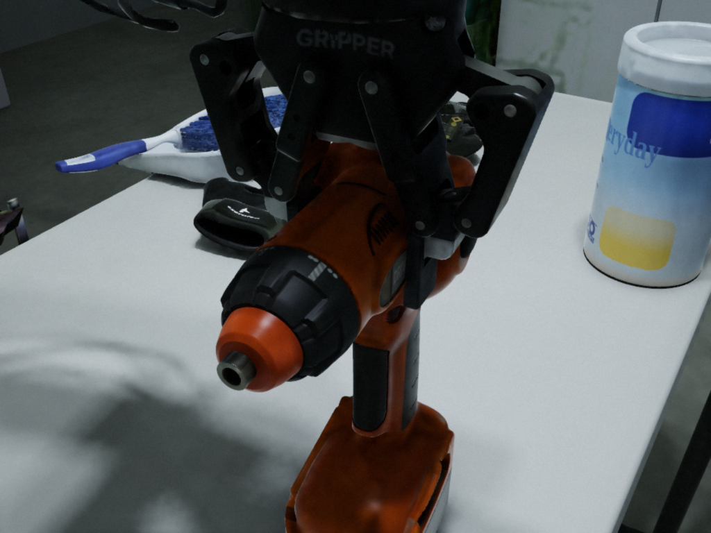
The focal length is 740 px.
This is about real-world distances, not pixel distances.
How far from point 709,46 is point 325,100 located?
0.48 meters

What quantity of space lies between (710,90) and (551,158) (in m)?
0.33

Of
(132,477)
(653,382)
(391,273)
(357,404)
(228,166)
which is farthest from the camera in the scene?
(653,382)

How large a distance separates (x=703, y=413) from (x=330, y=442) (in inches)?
31.88

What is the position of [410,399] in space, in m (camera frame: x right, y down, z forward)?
(0.031, 0.074, 0.410)

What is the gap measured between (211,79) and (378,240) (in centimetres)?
9.3

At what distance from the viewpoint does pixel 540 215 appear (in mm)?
782

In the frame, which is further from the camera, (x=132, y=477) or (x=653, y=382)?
(x=653, y=382)

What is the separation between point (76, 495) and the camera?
19.12 inches

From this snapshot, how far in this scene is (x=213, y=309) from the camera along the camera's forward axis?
0.65 m

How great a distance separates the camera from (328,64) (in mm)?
269

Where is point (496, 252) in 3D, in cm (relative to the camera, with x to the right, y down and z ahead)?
(13.8, -1.4, 72.4)

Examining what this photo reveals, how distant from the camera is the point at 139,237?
756 millimetres

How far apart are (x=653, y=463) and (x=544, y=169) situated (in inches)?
39.92

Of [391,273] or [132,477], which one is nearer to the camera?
[391,273]

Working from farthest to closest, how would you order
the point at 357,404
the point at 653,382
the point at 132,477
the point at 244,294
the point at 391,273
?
the point at 653,382, the point at 132,477, the point at 357,404, the point at 391,273, the point at 244,294

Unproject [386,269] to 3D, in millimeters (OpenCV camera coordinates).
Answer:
(12, 1, 280)

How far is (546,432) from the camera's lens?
0.53 m

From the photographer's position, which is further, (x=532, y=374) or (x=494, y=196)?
(x=532, y=374)

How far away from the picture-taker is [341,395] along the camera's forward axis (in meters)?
0.56

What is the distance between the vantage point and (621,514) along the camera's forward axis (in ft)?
1.62

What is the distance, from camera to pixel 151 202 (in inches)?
32.17

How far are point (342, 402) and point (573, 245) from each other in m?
0.37
